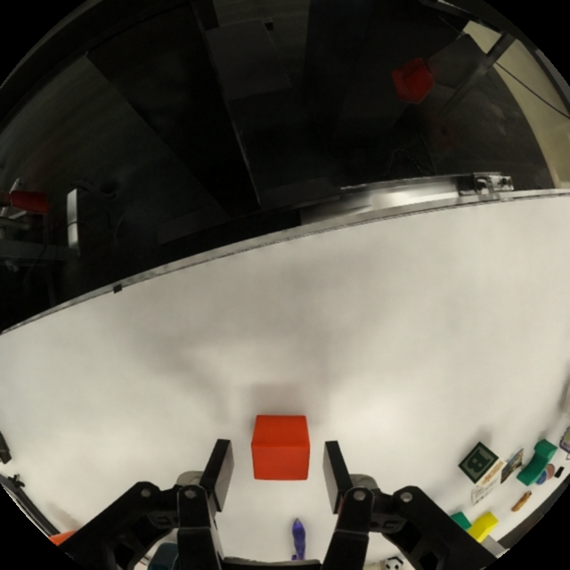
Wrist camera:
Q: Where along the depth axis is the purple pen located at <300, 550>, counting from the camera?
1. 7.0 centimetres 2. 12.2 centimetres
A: 2. 12.2 centimetres
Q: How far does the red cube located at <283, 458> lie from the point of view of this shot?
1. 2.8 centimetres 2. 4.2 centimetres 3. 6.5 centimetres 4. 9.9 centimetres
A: 4. 9.9 centimetres
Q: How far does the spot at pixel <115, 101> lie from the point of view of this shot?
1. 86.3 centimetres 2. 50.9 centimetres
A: 1. 86.3 centimetres
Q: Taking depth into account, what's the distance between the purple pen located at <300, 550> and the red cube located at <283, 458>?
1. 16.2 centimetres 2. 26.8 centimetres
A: 1. 16.2 centimetres
